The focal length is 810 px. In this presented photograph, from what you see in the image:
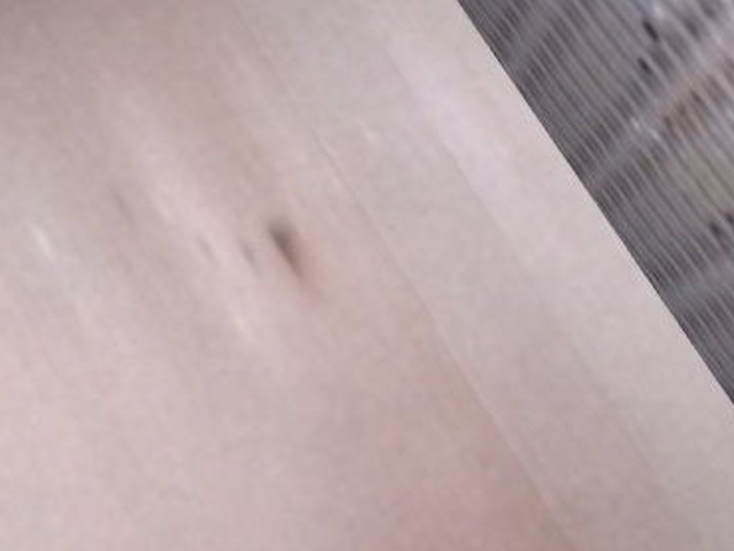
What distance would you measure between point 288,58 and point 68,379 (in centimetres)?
11.6

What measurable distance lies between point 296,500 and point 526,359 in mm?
77

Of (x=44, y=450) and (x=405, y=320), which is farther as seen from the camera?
(x=405, y=320)

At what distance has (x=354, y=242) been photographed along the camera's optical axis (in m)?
0.237

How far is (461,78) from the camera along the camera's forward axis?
257 millimetres

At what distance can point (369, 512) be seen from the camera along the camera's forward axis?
0.703 ft

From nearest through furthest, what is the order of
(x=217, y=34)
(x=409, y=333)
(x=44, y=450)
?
1. (x=44, y=450)
2. (x=409, y=333)
3. (x=217, y=34)

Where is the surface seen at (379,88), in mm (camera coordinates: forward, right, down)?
(253, 4, -57)

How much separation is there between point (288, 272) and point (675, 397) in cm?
11.8

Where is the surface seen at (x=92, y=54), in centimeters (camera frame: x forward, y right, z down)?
(24.5, -8.2, -6.6)

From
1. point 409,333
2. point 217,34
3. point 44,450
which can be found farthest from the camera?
point 217,34

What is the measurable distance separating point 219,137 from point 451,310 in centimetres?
8.5

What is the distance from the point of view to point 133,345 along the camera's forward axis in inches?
8.67

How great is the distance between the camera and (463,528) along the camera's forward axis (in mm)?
216

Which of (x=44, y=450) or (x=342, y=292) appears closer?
(x=44, y=450)

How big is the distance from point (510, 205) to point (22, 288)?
14.3 cm

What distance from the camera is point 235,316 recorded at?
0.741 ft

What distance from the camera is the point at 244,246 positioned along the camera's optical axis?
232 mm

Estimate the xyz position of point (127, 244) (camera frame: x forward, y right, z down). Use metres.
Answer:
(0.229, -0.068, -0.009)

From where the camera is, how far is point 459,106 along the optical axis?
0.833ft

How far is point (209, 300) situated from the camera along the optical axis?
22.6 cm

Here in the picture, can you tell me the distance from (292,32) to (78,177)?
0.259ft
